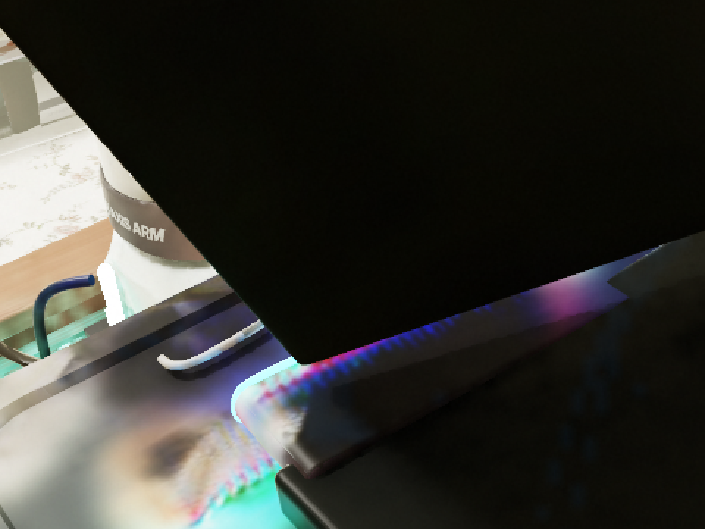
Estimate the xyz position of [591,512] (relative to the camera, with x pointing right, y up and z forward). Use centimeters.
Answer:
(7.8, -8.0, 37.5)

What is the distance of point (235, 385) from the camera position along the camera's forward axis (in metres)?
0.478

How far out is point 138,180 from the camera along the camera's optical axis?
0.329m

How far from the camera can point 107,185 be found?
2.385ft

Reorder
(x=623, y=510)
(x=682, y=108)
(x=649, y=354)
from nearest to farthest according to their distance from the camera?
(x=623, y=510), (x=682, y=108), (x=649, y=354)

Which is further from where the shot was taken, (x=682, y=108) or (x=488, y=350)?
(x=488, y=350)

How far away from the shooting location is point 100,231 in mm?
885

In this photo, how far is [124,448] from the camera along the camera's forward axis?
455 millimetres

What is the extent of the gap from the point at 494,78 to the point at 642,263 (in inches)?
6.04

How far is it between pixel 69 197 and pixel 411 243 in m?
0.825

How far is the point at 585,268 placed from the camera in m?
0.448

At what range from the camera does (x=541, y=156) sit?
0.389 m

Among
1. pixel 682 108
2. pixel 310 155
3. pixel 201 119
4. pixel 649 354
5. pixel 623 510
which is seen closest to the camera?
pixel 201 119

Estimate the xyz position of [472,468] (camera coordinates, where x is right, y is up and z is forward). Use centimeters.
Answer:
(4.1, -7.0, 39.5)

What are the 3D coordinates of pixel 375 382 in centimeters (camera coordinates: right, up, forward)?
(0.9, -4.4, 43.1)

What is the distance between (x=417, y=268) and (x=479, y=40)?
0.315 ft

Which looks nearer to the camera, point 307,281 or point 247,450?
point 307,281

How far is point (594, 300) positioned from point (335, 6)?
197 mm

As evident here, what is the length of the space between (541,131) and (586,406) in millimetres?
102

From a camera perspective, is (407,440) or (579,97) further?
(407,440)

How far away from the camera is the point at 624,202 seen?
1.399 feet

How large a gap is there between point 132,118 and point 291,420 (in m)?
0.148

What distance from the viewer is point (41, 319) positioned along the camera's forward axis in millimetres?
539
